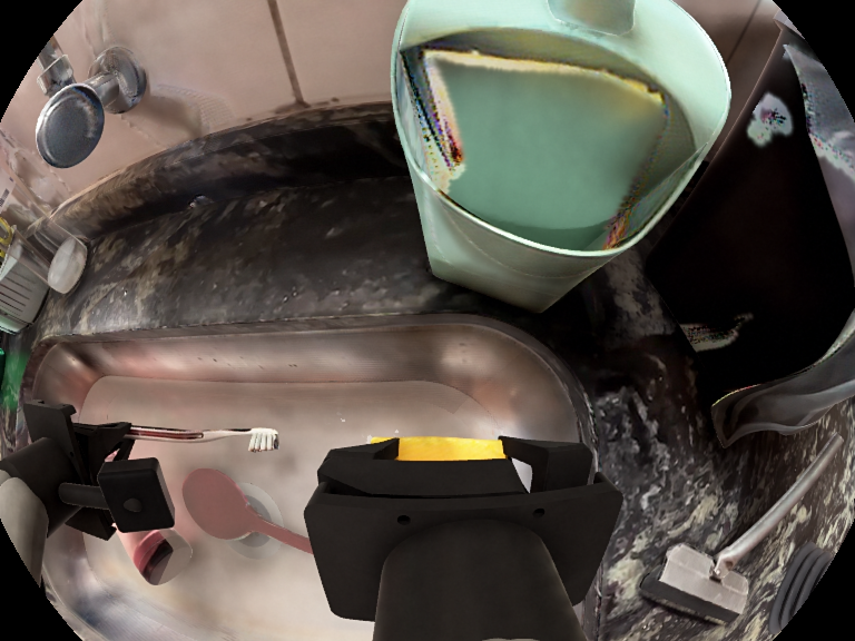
[request] Required end-effector translation to the clear bottle at (x=72, y=253)? Use inches. Return JSON. Positive means right and down and forward.
[reply] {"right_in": -14.5, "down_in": -5.7, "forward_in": 0.3}
[request] Given the gripper's current pointing direction, how far ahead of the fingertips is the toothbrush? Use inches. Return JSON.
[reply] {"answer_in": 1.8}
[request] lateral delta fingertips to the toothbrush
Use inches. Return JSON. Count right as positive.
[reply] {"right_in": -5.7}
